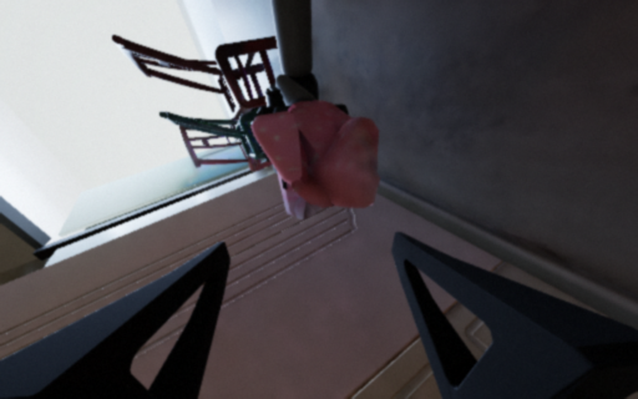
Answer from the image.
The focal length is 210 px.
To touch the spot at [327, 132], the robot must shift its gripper 1.3 centimeters to the right, 4.7 centimeters up and 5.7 centimeters forward.
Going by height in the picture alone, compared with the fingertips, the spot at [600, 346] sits lower.
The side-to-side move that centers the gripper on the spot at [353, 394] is 5.4 centimeters to the right.
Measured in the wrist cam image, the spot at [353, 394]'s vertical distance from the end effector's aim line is 30.6 centimeters down.
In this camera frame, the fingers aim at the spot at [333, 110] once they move up.
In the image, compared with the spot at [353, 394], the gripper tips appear higher.
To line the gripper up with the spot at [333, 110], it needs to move 2.0 centimeters to the right.
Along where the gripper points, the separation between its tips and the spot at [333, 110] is 8.2 centimeters.
